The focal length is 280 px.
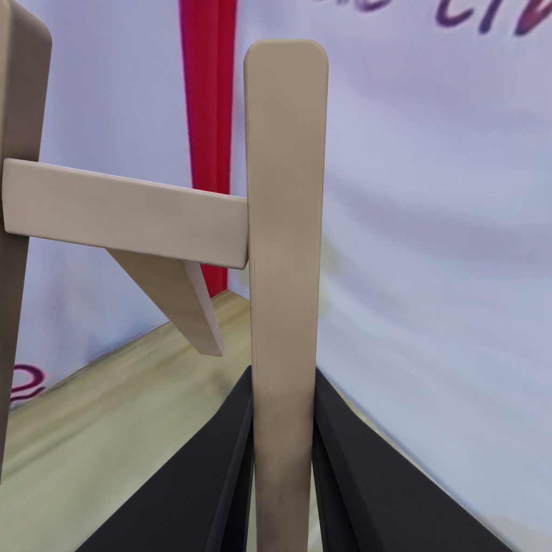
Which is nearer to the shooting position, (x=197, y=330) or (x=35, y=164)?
(x=35, y=164)

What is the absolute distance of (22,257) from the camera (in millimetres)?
80

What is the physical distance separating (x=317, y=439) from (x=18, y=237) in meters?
0.10

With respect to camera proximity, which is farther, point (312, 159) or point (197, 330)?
point (197, 330)

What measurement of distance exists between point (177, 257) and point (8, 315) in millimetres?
55

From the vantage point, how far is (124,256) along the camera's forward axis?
0.08m

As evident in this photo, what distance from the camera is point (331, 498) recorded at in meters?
0.08

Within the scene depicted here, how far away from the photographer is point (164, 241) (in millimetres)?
71

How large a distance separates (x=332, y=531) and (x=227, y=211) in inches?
3.40

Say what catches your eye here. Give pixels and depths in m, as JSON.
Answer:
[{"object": "light wooden easel stand", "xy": [282, 368], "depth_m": 0.080}]

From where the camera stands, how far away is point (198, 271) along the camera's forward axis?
0.349ft

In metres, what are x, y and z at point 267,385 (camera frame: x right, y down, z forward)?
(-0.003, 0.031, 0.081)

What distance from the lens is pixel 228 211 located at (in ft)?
0.23

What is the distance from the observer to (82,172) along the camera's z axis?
0.219 feet

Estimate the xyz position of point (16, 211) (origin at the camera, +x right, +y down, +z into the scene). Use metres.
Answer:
(-0.063, -0.016, 0.069)

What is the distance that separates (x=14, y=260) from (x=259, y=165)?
0.07m

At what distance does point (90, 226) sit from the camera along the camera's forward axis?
0.07 metres

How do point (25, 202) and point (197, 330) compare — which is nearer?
point (25, 202)
